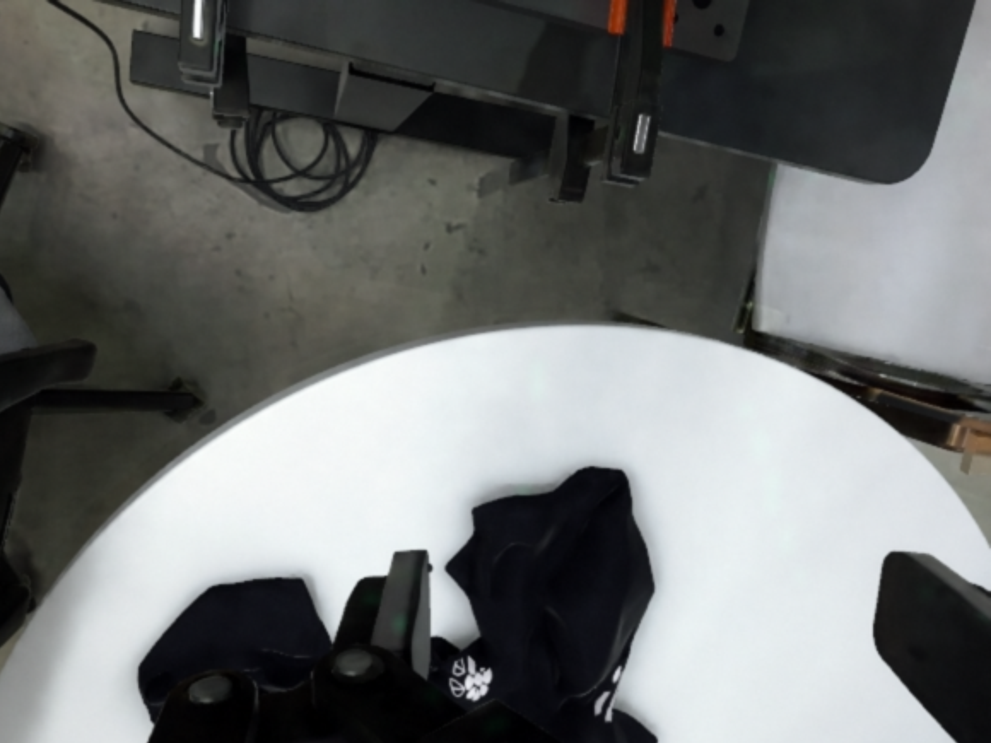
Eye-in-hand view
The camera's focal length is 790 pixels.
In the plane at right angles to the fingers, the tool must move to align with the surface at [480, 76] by 0.033 meters left and 0.134 meters up.
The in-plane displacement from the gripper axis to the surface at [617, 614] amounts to 0.065 meters right and 0.200 meters down.
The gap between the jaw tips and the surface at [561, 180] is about 0.340 meters.
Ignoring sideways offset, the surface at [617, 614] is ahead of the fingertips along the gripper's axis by 0.342 meters.
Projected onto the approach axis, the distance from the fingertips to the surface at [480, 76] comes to 0.273 meters.
